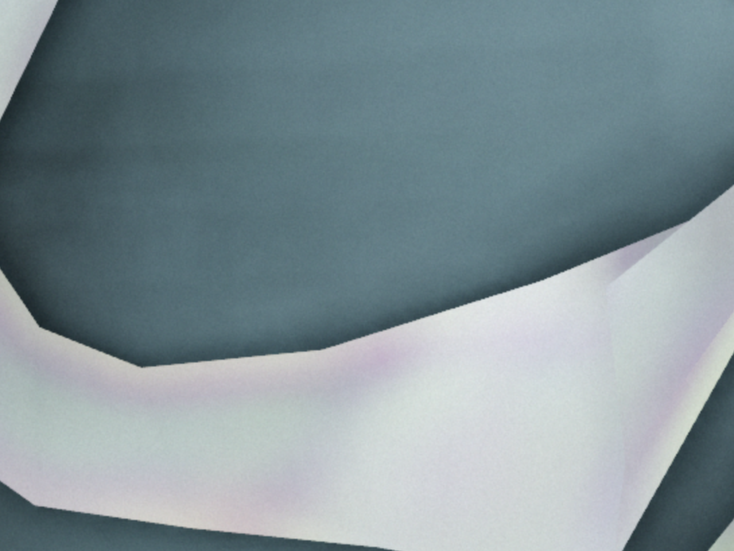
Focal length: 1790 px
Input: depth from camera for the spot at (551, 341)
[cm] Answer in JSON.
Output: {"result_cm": 8.5}
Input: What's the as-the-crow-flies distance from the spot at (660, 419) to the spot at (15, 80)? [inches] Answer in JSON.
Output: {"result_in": 1.2}
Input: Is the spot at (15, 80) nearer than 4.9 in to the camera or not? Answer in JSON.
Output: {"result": true}
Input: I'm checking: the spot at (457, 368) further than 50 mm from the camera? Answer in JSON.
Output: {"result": true}
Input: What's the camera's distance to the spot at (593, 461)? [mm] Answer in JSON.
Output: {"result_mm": 81}
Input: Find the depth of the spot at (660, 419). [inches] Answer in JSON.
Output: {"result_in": 3.0}
